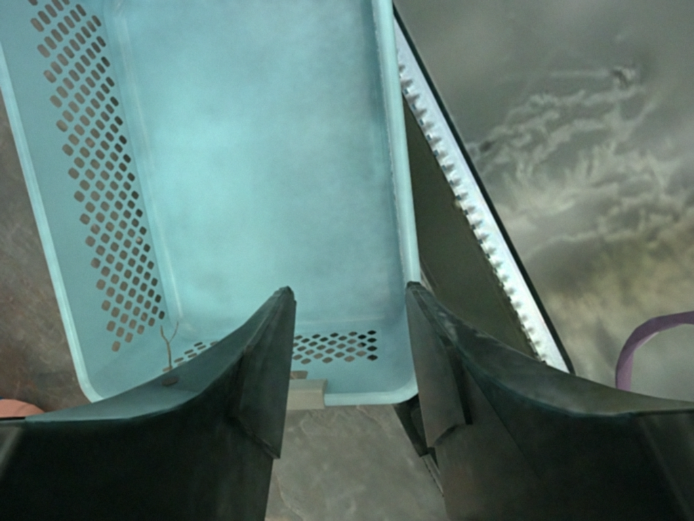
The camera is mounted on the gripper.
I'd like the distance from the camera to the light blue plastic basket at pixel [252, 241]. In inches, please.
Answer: 11 inches.
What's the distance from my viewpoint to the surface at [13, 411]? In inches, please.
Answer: 12 inches.
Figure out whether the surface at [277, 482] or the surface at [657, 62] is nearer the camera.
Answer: The surface at [657, 62].
